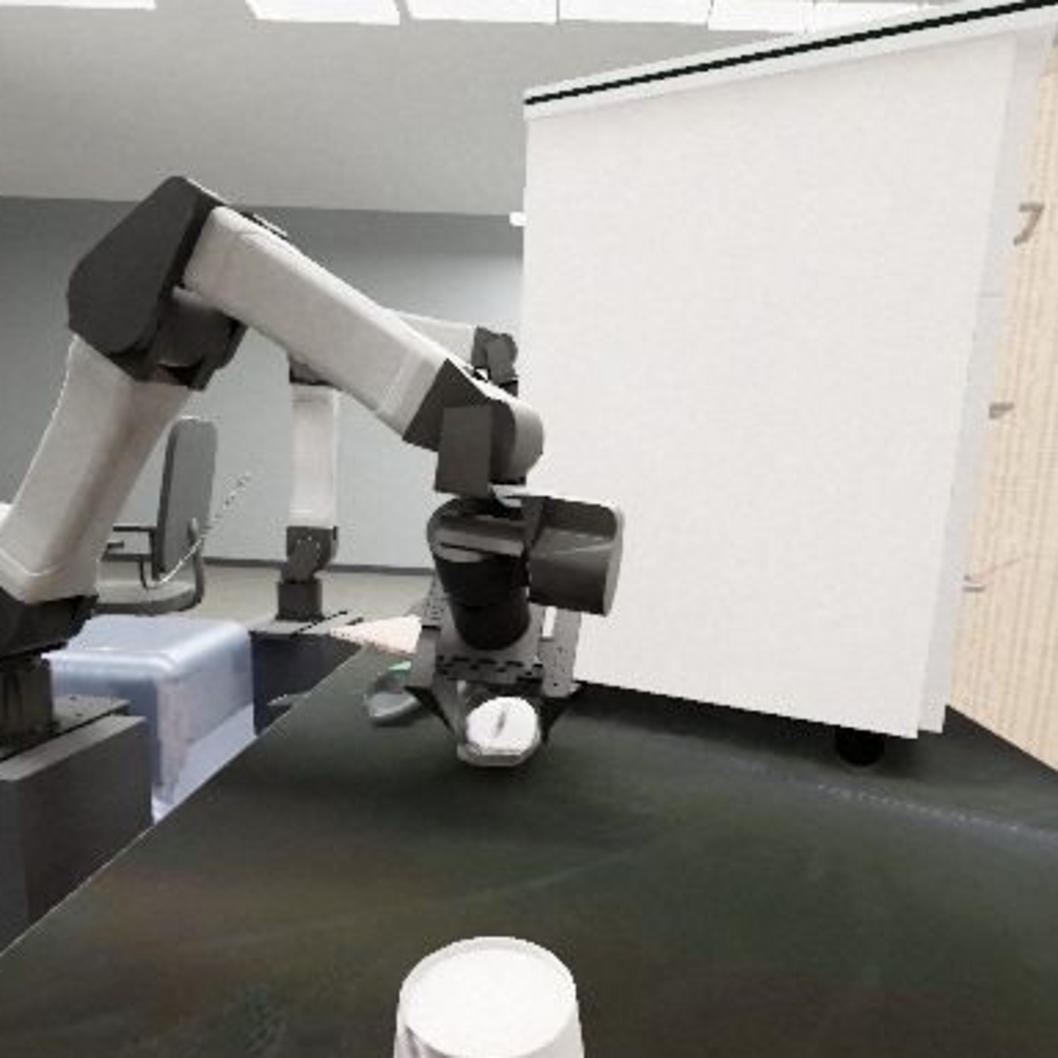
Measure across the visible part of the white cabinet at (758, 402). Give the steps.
Actual size ≈ 52.3 cm
Edge pixels: (729, 705), (795, 36)
Apparent size = √((795 - 729)² + (705 - 36)²) = 672 px
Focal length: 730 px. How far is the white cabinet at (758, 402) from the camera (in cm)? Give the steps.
Depth = focal length × actual size / apparent size = 730 × 52.3 / 672 = 56.8 cm
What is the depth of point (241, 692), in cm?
91.2
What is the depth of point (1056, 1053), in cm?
31.2
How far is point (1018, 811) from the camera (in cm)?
54.8
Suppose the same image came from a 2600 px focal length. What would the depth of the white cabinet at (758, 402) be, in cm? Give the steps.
Depth = focal length × actual size / apparent size = 2600 × 52.3 / 672 = 202.4 cm
